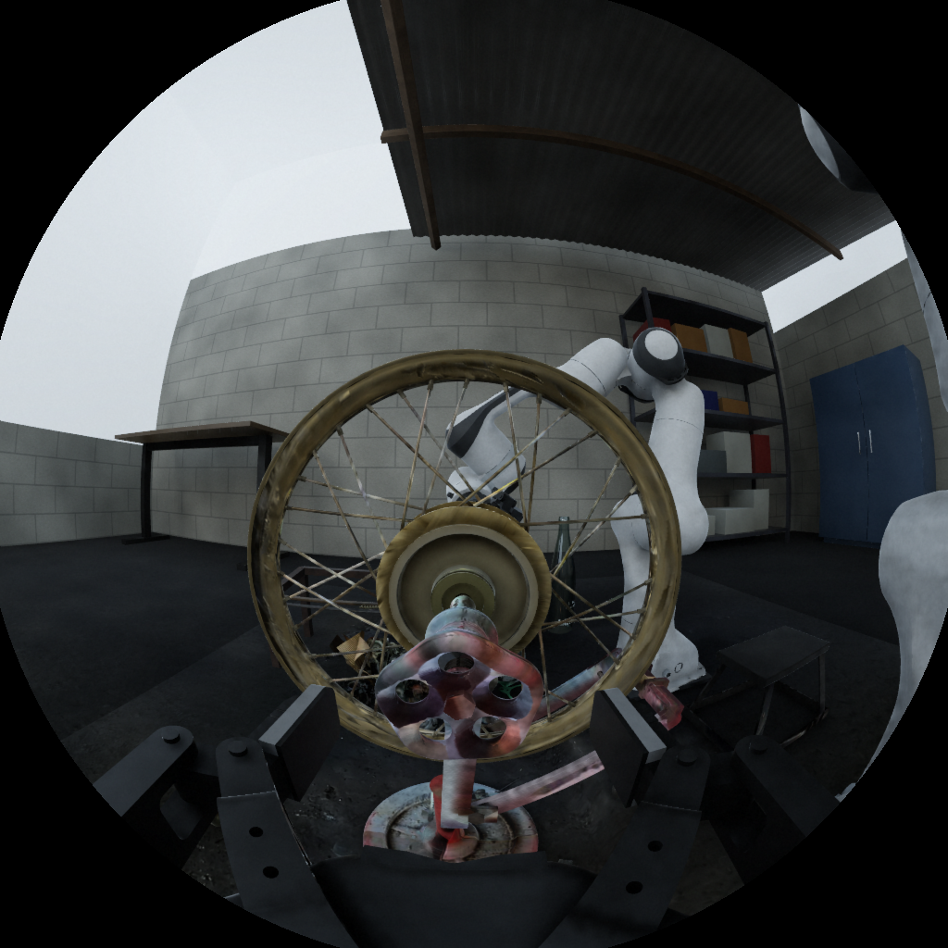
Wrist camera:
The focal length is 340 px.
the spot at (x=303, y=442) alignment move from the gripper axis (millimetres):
left 135, up 119
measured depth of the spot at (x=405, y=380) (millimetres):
258
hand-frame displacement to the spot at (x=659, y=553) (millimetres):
right 163, up 26, forward 161
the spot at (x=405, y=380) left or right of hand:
left
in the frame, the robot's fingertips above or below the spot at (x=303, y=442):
below
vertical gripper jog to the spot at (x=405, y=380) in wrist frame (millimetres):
up 168
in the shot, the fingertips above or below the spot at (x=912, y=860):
above
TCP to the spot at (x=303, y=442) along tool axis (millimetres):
145
